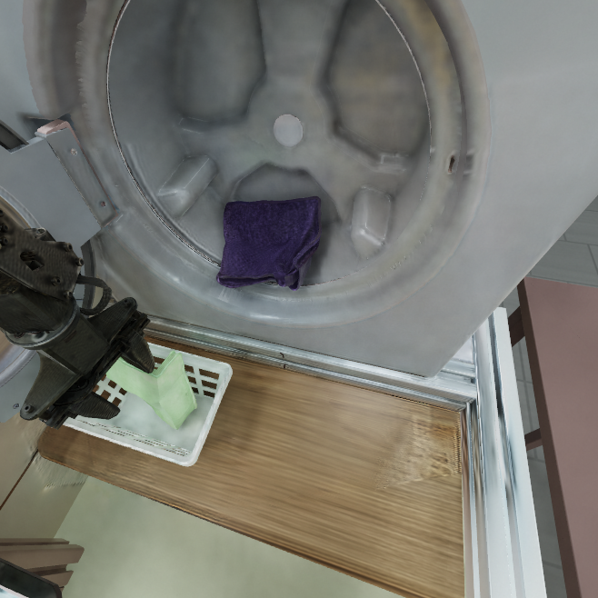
the purple towel at <288, 236> to the green towel at <164, 393> depth separation	6.3 cm
how much farther the spot at <597, 543> is than the spot at <1, 389>	16.0 cm
point-to-point distance the purple towel at <288, 236>–the green towel at <164, 393>	19.9 cm
the spot at <115, 380> rearward offset from the spot at <117, 19>	10.0 cm
